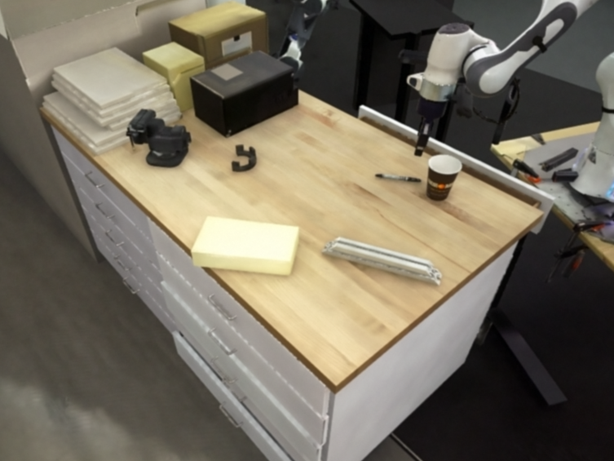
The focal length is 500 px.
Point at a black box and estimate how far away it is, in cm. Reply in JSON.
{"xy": [259, 93], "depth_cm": 171.7}
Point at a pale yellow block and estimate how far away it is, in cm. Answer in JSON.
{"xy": [249, 242], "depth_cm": 128.6}
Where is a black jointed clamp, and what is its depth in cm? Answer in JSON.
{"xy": [164, 145], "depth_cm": 161.1}
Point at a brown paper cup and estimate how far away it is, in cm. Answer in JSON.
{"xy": [437, 174], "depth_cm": 137.6}
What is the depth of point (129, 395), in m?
2.031
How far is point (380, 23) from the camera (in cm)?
269.5
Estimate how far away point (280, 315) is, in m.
1.184
